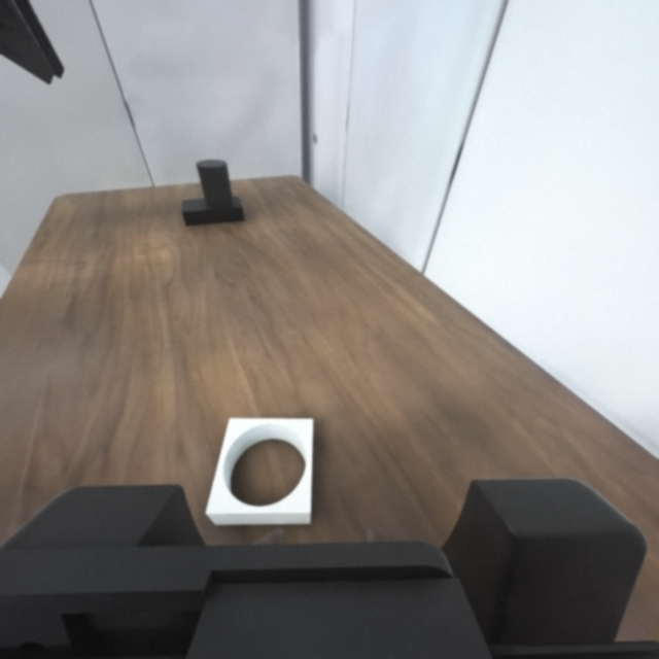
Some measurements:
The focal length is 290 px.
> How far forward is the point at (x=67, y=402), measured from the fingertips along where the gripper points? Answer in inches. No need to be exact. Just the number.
6
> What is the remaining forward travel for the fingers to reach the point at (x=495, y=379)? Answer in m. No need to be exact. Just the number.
0.19
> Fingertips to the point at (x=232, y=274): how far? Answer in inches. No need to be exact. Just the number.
16
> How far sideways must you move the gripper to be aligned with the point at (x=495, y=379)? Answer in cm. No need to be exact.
right: 20
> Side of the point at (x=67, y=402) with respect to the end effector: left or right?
left
